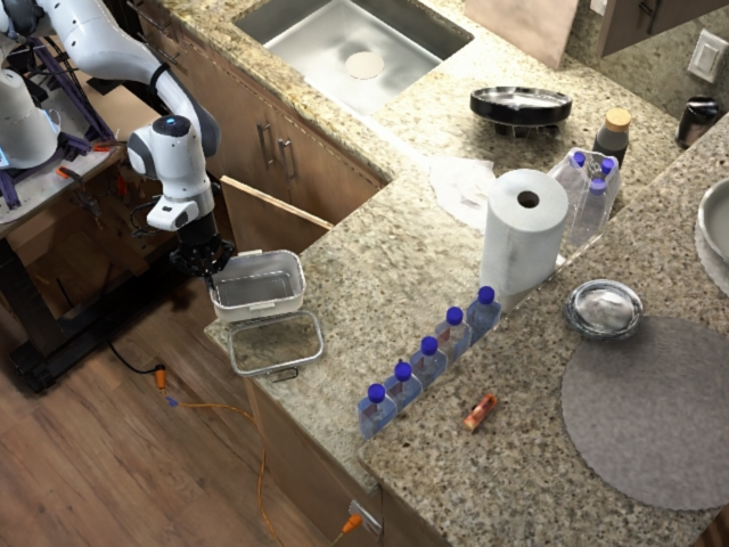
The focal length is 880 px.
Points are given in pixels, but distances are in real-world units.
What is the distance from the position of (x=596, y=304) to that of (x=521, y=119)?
1.674 feet

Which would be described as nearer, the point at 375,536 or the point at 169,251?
the point at 375,536

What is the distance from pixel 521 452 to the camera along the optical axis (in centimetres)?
154.1

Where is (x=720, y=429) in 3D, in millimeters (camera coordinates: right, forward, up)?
(623, 1552, -272)

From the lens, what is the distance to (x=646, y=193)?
6.103 feet

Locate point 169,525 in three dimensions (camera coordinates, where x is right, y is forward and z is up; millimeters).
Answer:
(-549, 2476, -709)

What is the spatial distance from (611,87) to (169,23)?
1233 millimetres

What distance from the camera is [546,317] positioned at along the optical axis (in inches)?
66.74

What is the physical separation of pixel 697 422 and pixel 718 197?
0.511 meters

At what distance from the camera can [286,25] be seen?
2.567m

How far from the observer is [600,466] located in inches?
59.76

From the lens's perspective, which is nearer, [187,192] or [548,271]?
[187,192]

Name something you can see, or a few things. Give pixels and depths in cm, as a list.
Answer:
- lunch box lid [252, 351]: 179.2 cm
- white lunch box [267, 286]: 182.7 cm
- black pot lid [492, 105]: 198.6 cm
- round placemat [627, 408]: 157.9 cm

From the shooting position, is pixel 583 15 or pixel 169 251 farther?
pixel 169 251

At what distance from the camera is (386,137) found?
2.130 metres

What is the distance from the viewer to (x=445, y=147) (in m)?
2.106

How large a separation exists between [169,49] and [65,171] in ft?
2.005

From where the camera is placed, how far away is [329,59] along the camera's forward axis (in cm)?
250.5
